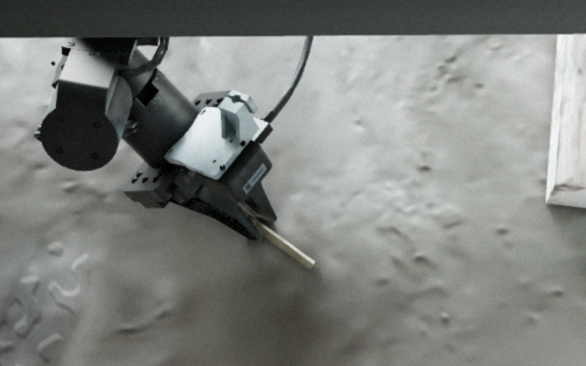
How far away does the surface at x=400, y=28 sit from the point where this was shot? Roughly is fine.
~0.8 m

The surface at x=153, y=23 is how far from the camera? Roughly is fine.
~0.8 m

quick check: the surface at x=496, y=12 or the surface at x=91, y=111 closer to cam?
The surface at x=496, y=12

